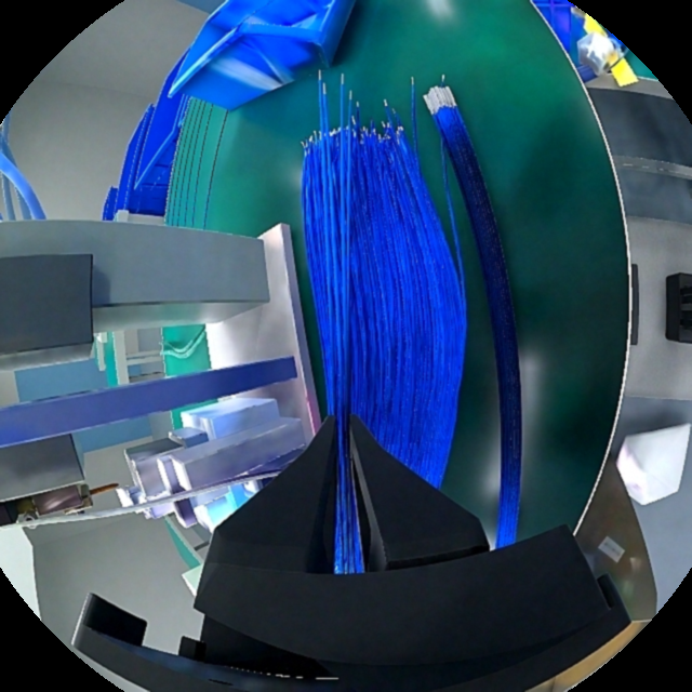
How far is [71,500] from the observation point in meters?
0.081

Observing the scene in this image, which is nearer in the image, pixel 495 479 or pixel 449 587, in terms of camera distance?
pixel 449 587

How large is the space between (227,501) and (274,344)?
0.367 feet

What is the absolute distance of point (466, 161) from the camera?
10.5 centimetres

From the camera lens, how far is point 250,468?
0.142 metres

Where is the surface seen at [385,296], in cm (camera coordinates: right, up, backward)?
(1.8, 2.2, -12.3)

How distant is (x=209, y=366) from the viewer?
0.900 feet

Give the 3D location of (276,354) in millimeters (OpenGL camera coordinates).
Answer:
(-47, -5, -186)

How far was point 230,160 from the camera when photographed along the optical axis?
22.7cm

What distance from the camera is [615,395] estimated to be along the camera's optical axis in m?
0.083

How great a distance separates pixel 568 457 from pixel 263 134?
12.41 inches

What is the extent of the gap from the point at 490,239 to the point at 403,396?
3.18 inches

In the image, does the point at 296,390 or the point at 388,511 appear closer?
the point at 388,511

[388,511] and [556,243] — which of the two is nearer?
[388,511]

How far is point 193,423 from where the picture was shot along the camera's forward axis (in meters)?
0.169

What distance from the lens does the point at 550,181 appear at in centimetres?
8.9

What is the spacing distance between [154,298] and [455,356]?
0.497 ft
